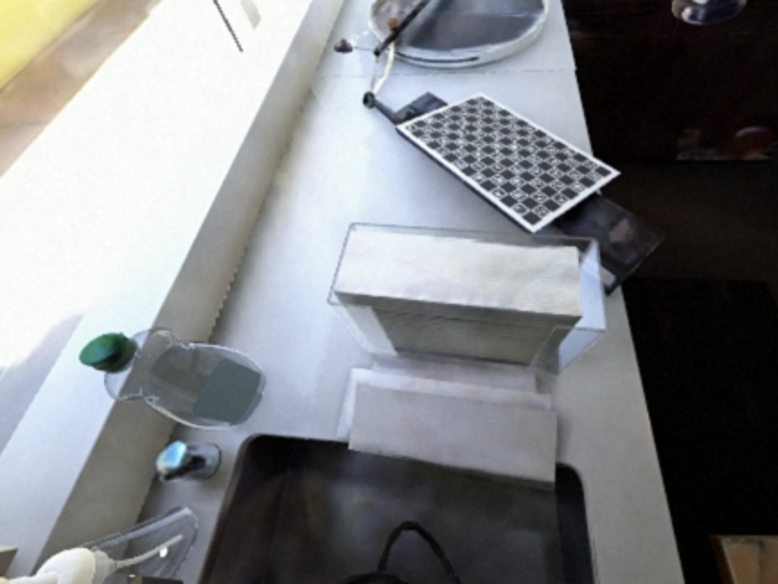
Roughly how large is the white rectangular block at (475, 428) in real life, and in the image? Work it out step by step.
True size ≈ 26.0 cm
Edges: (343, 403), (556, 444)
Apparent size = √((556 - 343)² + (444 - 403)²) = 217 px
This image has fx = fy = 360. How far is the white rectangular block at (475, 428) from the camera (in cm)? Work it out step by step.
Depth = focal length × true size / apparent size = 360 × 26.0 / 217 = 43.1 cm
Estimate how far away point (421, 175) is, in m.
0.66
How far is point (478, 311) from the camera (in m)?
0.34
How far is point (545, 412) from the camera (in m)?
0.42
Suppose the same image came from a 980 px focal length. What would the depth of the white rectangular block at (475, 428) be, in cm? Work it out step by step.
Depth = focal length × true size / apparent size = 980 × 26.0 / 217 = 117.4 cm
